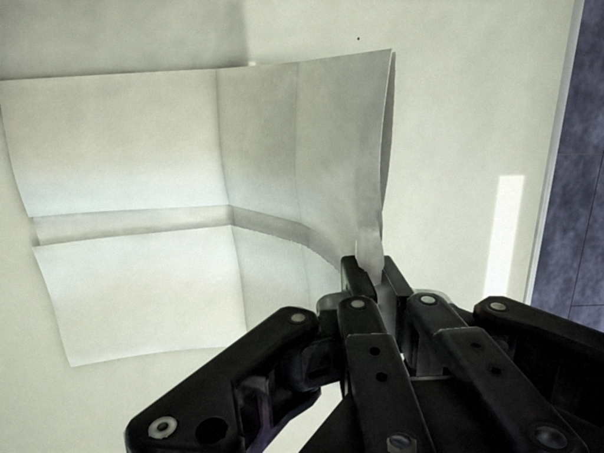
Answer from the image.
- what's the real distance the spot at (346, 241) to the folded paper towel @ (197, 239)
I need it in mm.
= 115
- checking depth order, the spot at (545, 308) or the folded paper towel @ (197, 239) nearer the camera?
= folded paper towel @ (197, 239)
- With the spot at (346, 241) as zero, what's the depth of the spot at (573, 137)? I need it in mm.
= 955
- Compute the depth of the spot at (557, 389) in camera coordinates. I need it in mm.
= 111
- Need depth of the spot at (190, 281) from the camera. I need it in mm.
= 269
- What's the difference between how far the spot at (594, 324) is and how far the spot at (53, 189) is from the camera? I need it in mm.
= 1080
